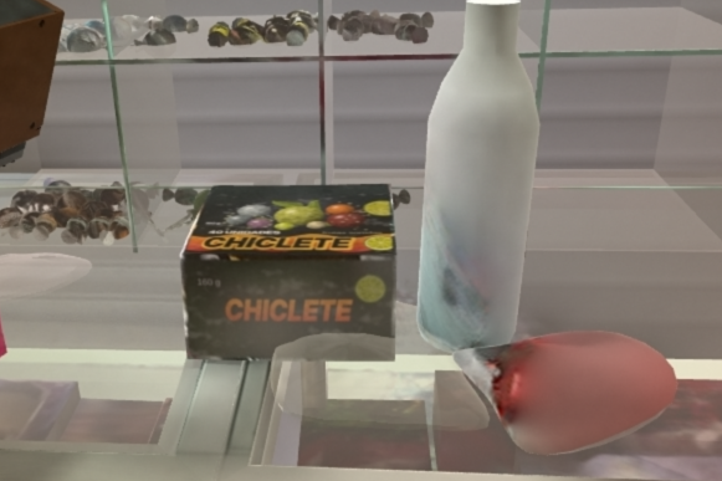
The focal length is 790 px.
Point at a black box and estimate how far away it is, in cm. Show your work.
Location: (288, 249)
Opposite edges: (181, 273), (396, 271)
Span in the image = sqrt((396 - 181)**2 + (273 - 271)**2) = 215 px
Physical span ~ 12.5 cm
Distance = focal length * physical span / span in the image = 790 * 12.5 / 215 = 45.9 cm
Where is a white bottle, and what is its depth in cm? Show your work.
Location: (466, 303)
Opposite edges: (425, 171), (533, 177)
Span in the image = sqrt((533 - 425)**2 + (177 - 171)**2) = 108 px
Physical span ~ 5.9 cm
Distance = focal length * physical span / span in the image = 790 * 5.9 / 108 = 43.2 cm
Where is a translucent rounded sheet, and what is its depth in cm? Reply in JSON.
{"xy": [27, 279], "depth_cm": 57.8}
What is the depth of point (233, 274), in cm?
46.0
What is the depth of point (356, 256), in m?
0.449
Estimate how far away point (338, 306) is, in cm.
46.3
